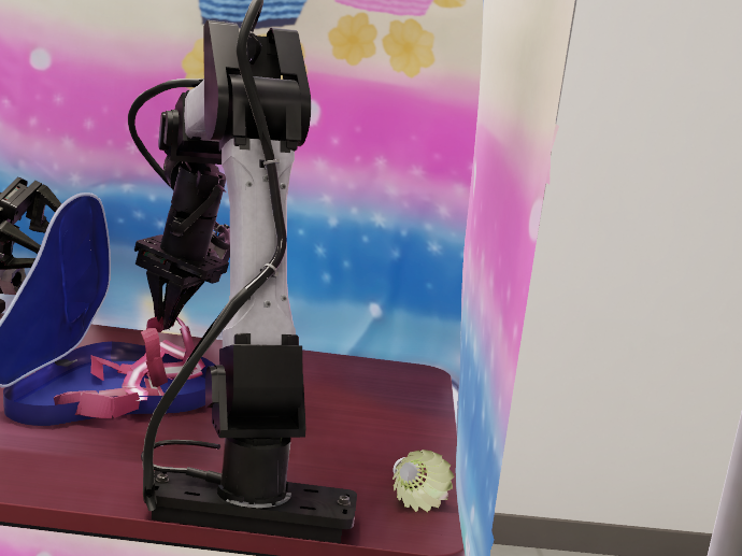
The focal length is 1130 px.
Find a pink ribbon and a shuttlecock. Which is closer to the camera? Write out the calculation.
Pink ribbon: pixel (163, 371), depth: about 138.5 cm
Shuttlecock: pixel (437, 493), depth: about 117.1 cm
Compare the depths: 117.1 < 138.5
Answer: shuttlecock
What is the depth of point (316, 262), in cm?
161.7
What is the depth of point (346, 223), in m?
1.592
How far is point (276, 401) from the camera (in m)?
1.051
